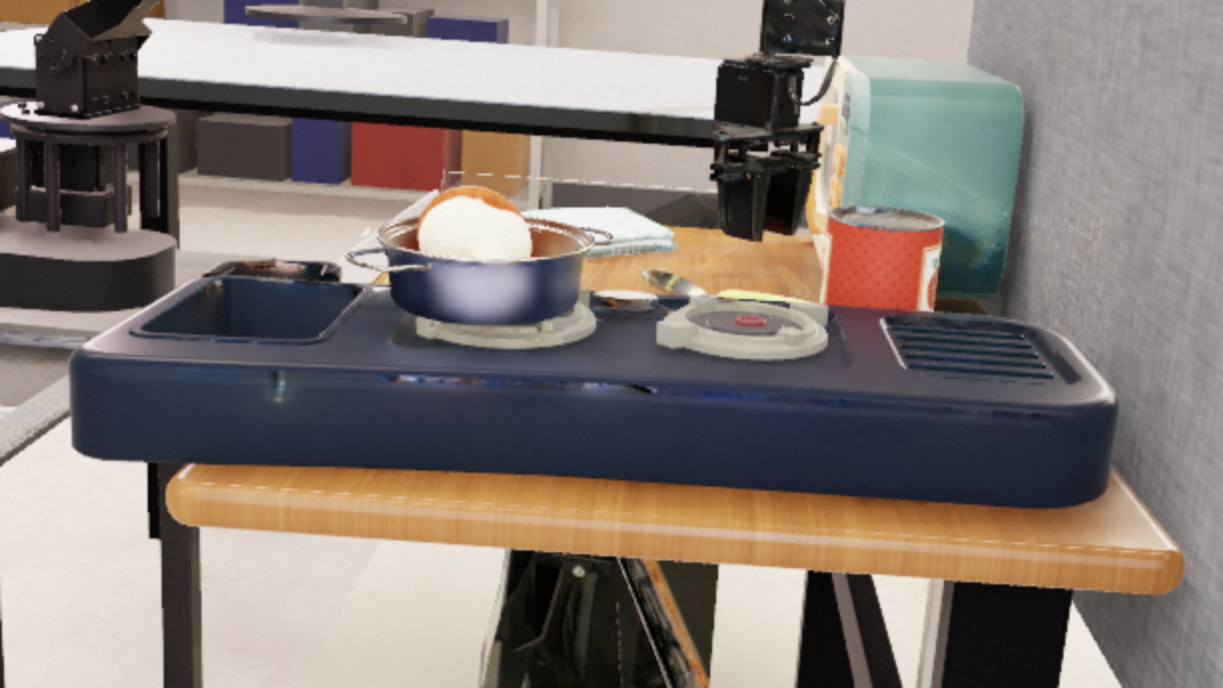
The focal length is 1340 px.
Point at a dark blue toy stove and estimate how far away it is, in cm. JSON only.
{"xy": [763, 361], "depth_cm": 60.6}
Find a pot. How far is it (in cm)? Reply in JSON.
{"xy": [477, 302], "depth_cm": 58.6}
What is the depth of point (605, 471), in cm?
56.2
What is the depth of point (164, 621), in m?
1.11
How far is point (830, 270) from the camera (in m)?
0.74
